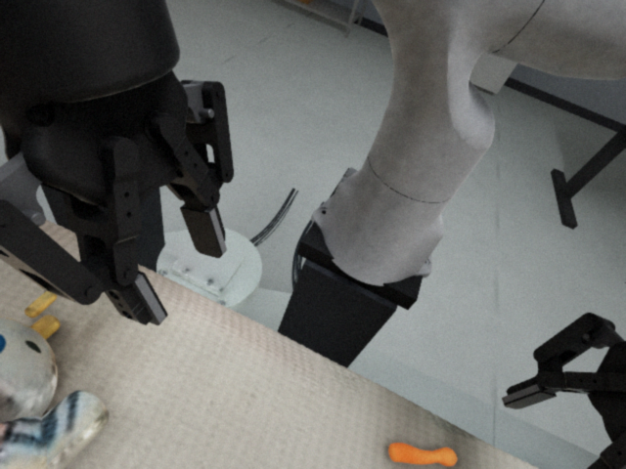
[request] Find the distance between the spot at pixel (582, 13) and the camera. (in cm) Roughly is fine.
[reply] Around 24 centimetres.
[request] For this image, determine the depth of the spot at pixel (370, 437). (in cm) Roughly is fine.
[reply] Around 36 centimetres.
[request] what depth is the spot at pixel (185, 84) at
(in cm) Roughly is fine.
[reply] Around 20 centimetres.
[request] What's the range from the camera to the spot at pixel (144, 276)? (in cm) Roughly is fine.
[reply] Around 18 centimetres.
[request] Depth reading at the spot at pixel (397, 153)? (in cm) Roughly is fine.
[reply] Around 36 centimetres.
[request] Judging from the image, how far is the spot at pixel (185, 84) from the spot at pixel (144, 276)? (in cm) Roughly is fine.
[reply] Around 11 centimetres.
[request] how far between the spot at pixel (582, 13) and the spot at pixel (265, 366)
(in cm) Roughly is fine.
[reply] Around 40 centimetres.
[request] So how far away from us is the spot at pixel (265, 366) in this picture? (in cm) Roughly is fine.
[reply] Around 38 centimetres.
